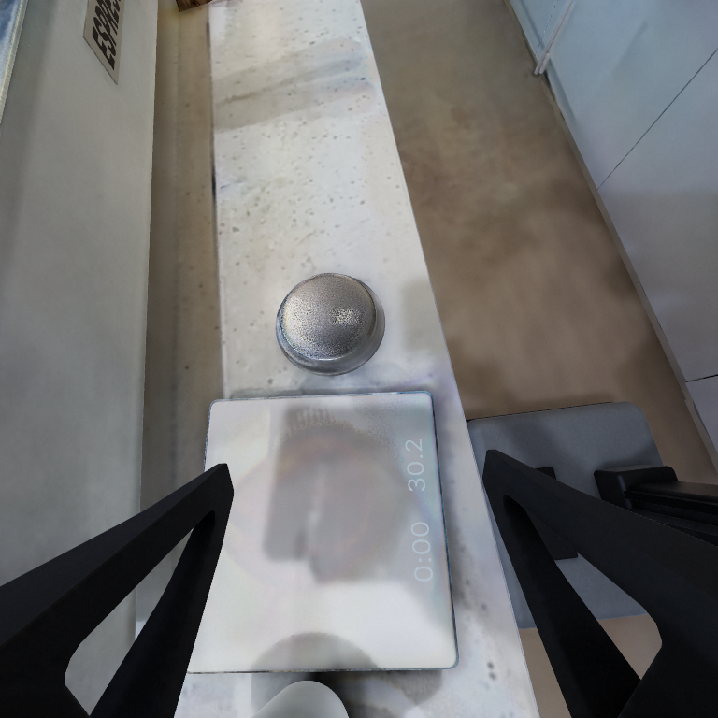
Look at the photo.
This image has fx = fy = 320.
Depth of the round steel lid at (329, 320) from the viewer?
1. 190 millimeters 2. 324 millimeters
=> 1
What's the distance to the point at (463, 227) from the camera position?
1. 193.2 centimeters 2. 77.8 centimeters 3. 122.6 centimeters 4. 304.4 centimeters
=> 3
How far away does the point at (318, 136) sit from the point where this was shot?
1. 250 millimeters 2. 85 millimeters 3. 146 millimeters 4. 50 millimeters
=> 1
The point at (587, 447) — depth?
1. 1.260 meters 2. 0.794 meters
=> 2
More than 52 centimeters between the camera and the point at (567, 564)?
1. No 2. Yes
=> 2
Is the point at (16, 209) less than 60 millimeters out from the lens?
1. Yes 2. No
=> 2
